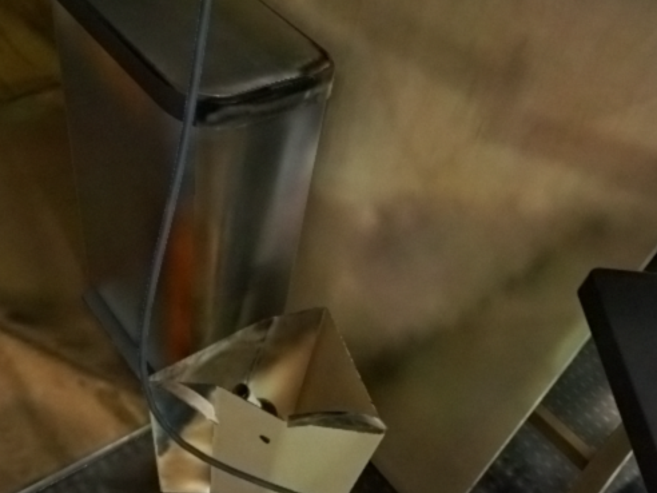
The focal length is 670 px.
[INFO] which farther point (218, 365) vs point (609, 345): Point (218, 365)
[INFO] point (502, 341) z distance from camera: 0.883m
[INFO] greater camera distance (point (183, 144), point (287, 258)): Point (287, 258)
[INFO] depth reading for point (377, 83): 0.906m
[INFO] point (263, 424) z-depth: 0.901m
[INFO] real distance point (183, 144) to point (609, 345): 0.373m
[INFO] point (502, 341) ↔ point (377, 83) distance: 0.368m
